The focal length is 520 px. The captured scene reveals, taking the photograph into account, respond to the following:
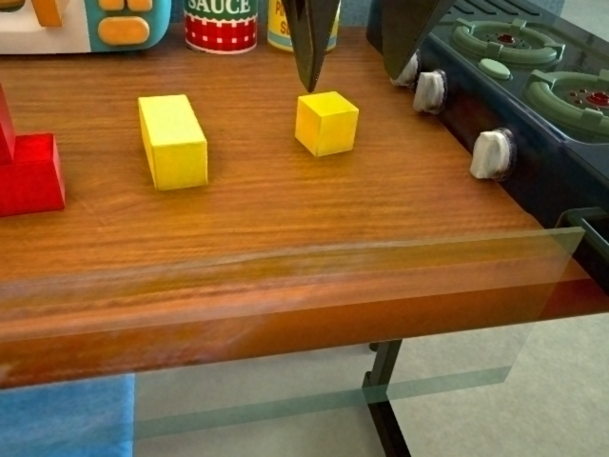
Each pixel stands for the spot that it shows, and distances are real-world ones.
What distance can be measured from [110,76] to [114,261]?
0.714ft

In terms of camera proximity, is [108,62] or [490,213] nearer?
[490,213]

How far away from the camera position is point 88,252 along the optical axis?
245 millimetres

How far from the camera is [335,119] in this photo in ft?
1.05

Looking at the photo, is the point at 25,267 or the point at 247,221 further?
the point at 247,221

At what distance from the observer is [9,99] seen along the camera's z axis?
14.10 inches

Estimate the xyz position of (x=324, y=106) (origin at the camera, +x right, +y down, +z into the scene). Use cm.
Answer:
(1.2, -7.7, 32.6)

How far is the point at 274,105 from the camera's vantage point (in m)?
0.39

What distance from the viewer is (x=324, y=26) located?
9.76 inches

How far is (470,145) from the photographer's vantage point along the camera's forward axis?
0.35 m

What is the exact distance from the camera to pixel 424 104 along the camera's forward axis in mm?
389

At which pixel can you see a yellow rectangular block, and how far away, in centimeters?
(165,143), 27.4 centimeters

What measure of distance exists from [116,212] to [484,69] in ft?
0.87

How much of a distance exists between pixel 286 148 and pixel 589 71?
23.8 cm

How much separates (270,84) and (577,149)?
23.5 cm

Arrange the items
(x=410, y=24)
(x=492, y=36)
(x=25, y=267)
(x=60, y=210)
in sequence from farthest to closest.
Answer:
(x=492, y=36), (x=410, y=24), (x=60, y=210), (x=25, y=267)

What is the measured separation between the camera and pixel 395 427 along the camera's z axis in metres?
0.89

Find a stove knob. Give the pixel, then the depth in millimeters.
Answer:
[489, 144], 308 millimeters

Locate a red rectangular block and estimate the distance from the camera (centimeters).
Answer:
[37,157], 25.1 centimeters

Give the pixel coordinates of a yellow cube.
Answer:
(324, 122)

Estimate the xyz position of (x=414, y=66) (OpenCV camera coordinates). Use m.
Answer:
(0.088, -0.129, 0.413)
